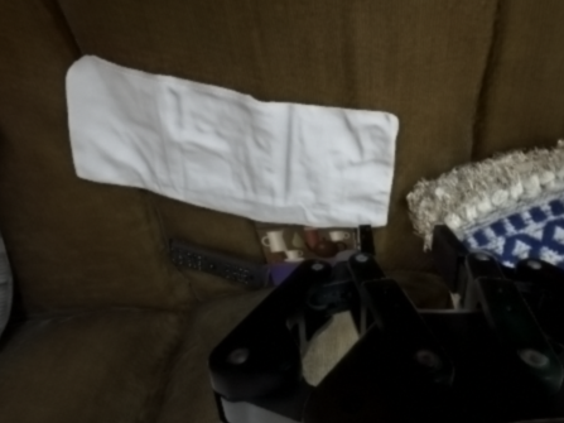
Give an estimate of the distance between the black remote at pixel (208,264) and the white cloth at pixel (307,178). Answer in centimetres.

Somewhere around 24.0 cm.

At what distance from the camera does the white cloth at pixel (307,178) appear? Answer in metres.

Maybe 0.413 m.

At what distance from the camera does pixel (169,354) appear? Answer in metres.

About 0.554 m from the camera.

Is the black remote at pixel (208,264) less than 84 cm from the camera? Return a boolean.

True

